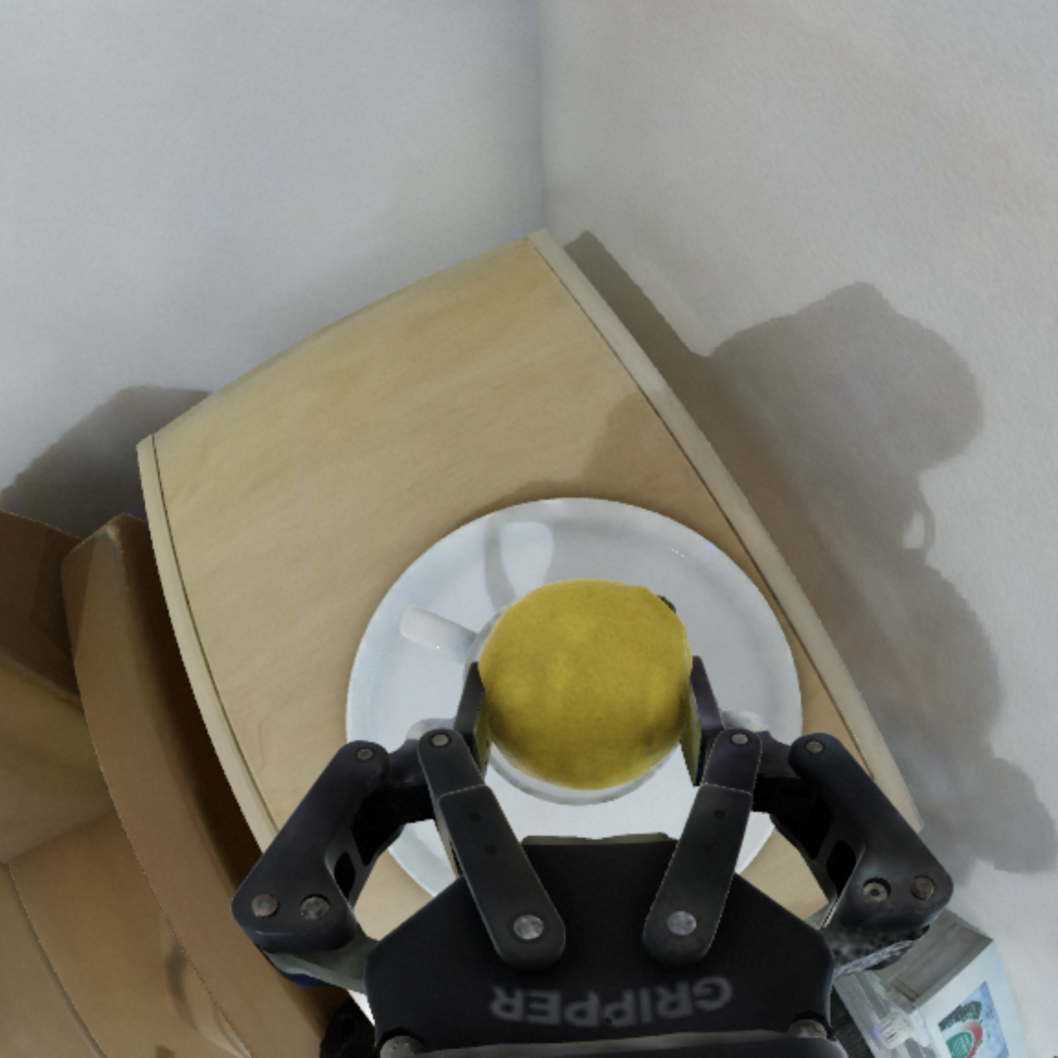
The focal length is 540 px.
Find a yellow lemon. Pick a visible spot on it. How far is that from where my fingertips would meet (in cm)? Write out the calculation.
Where the fingertips would meet: pixel (584, 678), depth ≈ 17.2 cm
Yellow lemon: pixel (546, 664), depth ≈ 13.7 cm
Forward = object depth - fingertip depth = 13.7 - 17.2 = -3.5 cm
Right of the fingertips ≈ -1.1 cm
Down from the fingertips ≈ -1.4 cm
Total distance = √(forward² + right² + down²) = √((-3.5)² + (-1.1)² + (-1.4)²) = 3.9 cm
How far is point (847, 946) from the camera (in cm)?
7.0
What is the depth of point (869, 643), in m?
0.426
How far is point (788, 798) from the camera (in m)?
0.116
